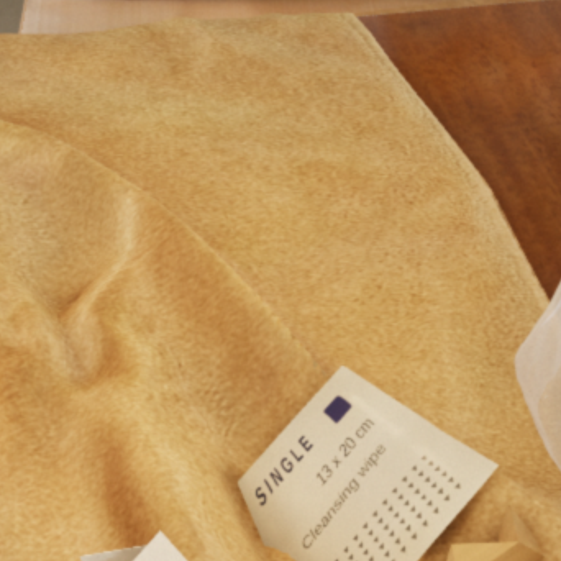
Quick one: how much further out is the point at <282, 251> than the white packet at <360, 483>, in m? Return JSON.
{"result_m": 0.150}
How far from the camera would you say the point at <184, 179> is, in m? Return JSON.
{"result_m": 0.857}
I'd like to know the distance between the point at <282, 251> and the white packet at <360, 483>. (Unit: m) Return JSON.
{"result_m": 0.177}
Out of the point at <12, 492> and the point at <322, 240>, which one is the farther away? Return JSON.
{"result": "point at <322, 240>"}
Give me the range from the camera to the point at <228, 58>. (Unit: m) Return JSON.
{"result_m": 0.950}
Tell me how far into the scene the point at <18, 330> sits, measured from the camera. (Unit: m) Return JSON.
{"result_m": 0.726}
